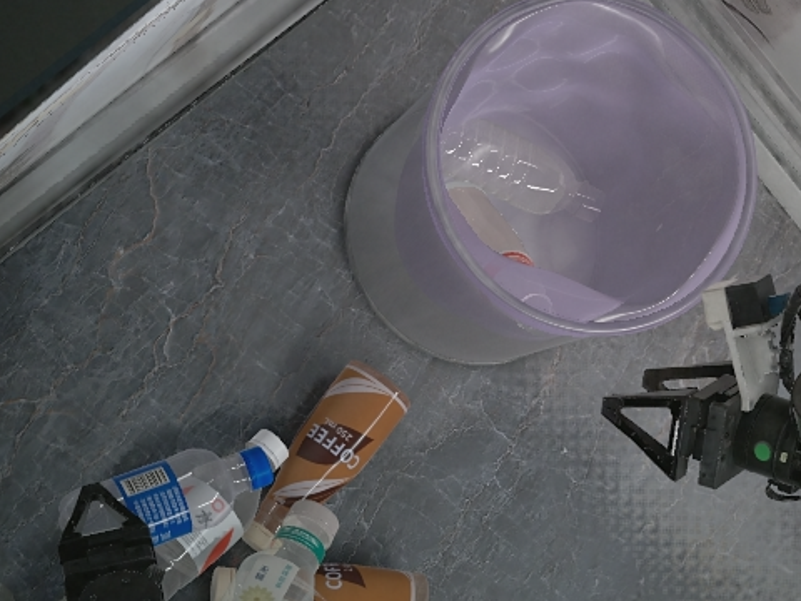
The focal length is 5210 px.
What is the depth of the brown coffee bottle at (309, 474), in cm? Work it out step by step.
Physical span ≈ 14.7 cm
Edges: (268, 528), (385, 377)
Span in pixels = sqrt((385 - 268)^2 + (528 - 377)^2) = 191 px
Distance = focal length * physical span / span in pixels = 5210 * 14.7 / 191 = 401.0 cm
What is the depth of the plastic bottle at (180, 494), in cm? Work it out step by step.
Physical span ≈ 5.9 cm
Edges: (166, 457), (195, 532)
Span in pixels = sqrt((195 - 166)^2 + (532 - 457)^2) = 80 px
Distance = focal length * physical span / span in pixels = 5210 * 5.9 / 80 = 384.2 cm
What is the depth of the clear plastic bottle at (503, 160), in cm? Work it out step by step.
Physical span ≈ 5.2 cm
Edges: (489, 193), (515, 133)
Span in pixels = sqrt((515 - 489)^2 + (193 - 133)^2) = 65 px
Distance = focal length * physical span / span in pixels = 5210 * 5.2 / 65 = 416.8 cm
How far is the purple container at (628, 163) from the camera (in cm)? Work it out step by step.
Physical span ≈ 26.5 cm
Edges: (422, 163), (757, 163)
Span in pixels = 757 - 422 = 335 px
Distance = focal length * physical span / span in pixels = 5210 * 26.5 / 335 = 412.1 cm
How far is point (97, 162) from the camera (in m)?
4.07
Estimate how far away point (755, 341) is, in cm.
376.7
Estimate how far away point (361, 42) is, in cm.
414.9
